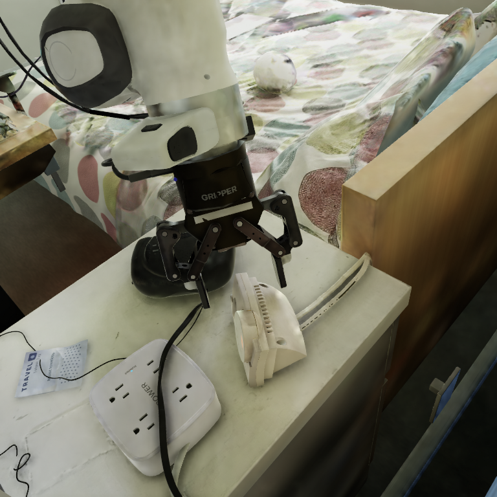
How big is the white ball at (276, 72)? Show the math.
Real size ≈ 14.9 cm
Edge pixels: (255, 64), (295, 80)
Size in pixels = √((295 − 255)² + (80 − 64)²) = 43 px
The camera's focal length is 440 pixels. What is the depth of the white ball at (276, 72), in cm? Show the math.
Distance from the camera = focal length × real size / size in pixels = 440 × 14.9 / 43 = 152.5 cm
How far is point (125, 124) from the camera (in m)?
1.524
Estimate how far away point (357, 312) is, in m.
0.524
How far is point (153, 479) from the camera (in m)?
0.417
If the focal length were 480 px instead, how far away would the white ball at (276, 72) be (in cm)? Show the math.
Distance from the camera = focal length × real size / size in pixels = 480 × 14.9 / 43 = 166.3 cm
